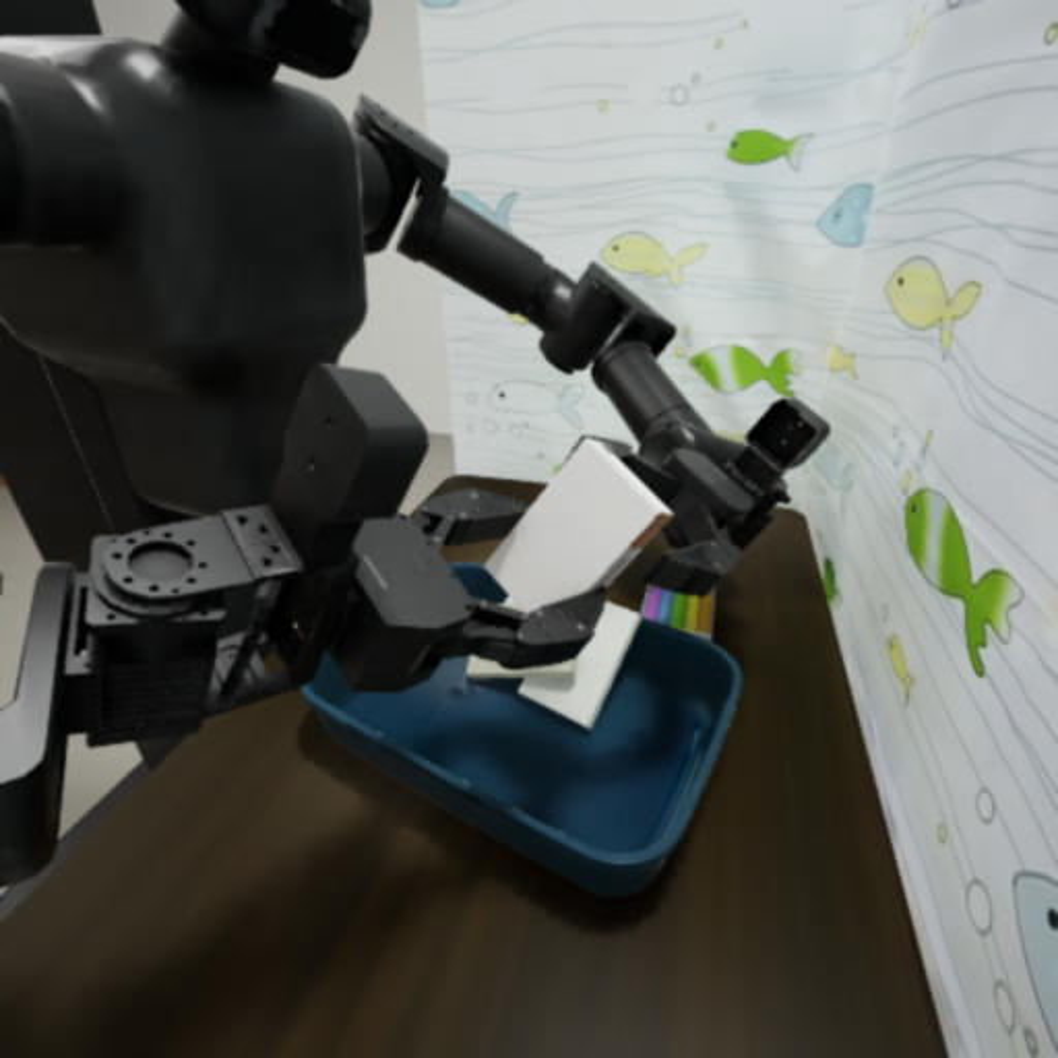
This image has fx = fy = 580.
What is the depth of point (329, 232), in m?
0.52
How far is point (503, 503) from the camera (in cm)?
41.6
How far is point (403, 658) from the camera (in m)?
0.29
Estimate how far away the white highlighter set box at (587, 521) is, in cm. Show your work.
Physical size ≈ 12.5 cm
Endpoints: (514, 601), (633, 473)
Size in pixels = √((633 − 514)² + (601 − 473)²) = 175 px
Distance = focal length × physical size ÷ size in pixels = 580 × 12.5 ÷ 175 = 41.4 cm
